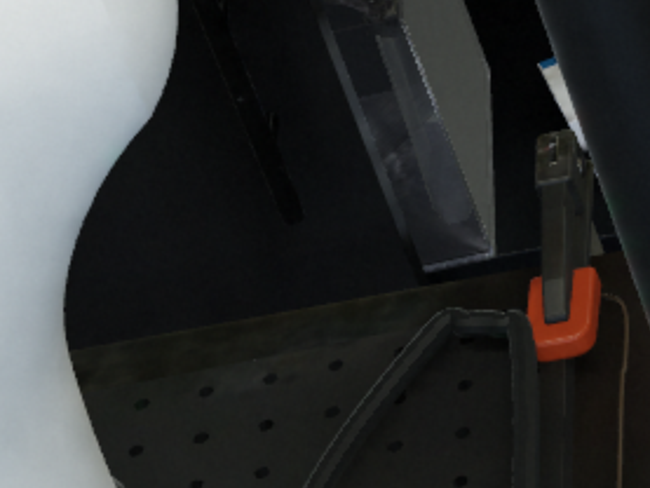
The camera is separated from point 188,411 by 1.79 metres.
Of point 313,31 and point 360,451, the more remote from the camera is point 313,31.
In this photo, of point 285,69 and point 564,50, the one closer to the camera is point 564,50.
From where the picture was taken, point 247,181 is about 2.31 metres away.
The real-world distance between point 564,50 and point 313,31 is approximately 1.11 metres.
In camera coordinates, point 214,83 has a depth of 2.27 metres.
